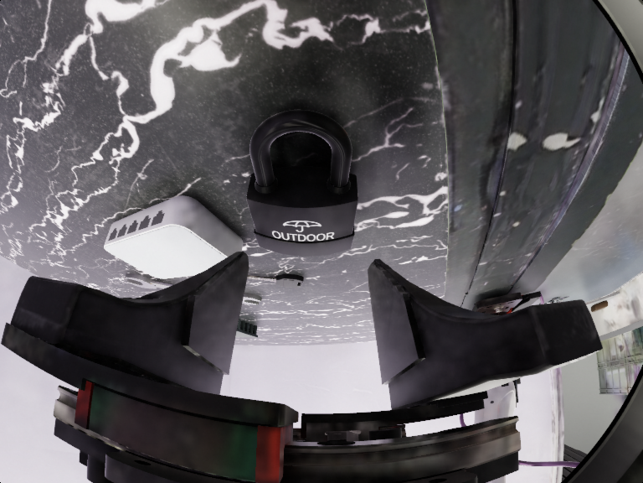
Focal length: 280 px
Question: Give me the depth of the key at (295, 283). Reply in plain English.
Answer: Measured from the camera, the key at (295, 283) is 27.2 cm away.

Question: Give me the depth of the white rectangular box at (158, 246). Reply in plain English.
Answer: Measured from the camera, the white rectangular box at (158, 246) is 16.8 cm away.

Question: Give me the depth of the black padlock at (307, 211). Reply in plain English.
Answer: Measured from the camera, the black padlock at (307, 211) is 12.5 cm away.

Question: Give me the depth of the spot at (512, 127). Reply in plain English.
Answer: Measured from the camera, the spot at (512, 127) is 10.7 cm away.

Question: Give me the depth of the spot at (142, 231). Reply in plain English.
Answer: Measured from the camera, the spot at (142, 231) is 15.2 cm away.

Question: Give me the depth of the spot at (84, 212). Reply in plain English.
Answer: Measured from the camera, the spot at (84, 212) is 16.8 cm away.

